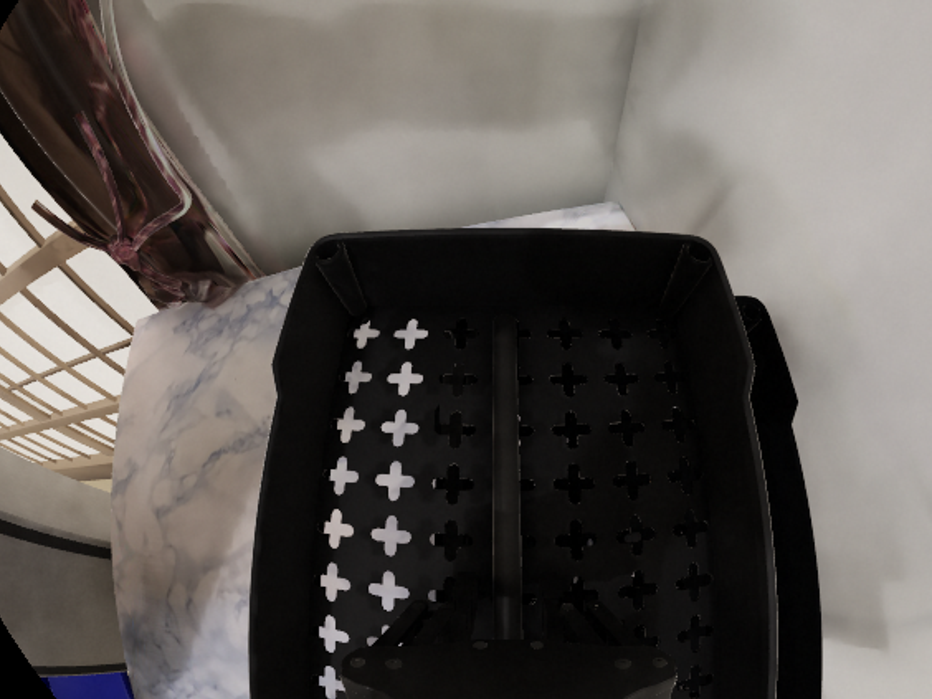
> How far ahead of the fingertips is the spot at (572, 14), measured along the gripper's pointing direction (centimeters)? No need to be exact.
It's 10 cm.
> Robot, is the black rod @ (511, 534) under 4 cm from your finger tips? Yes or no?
Yes
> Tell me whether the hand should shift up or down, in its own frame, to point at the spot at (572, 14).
Go up.
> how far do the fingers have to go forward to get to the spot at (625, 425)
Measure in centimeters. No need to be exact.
Around 10 cm forward.
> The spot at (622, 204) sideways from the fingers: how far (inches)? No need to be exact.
5 in right or so.
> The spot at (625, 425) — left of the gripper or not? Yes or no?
No
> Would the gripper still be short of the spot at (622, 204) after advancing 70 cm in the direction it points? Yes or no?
No
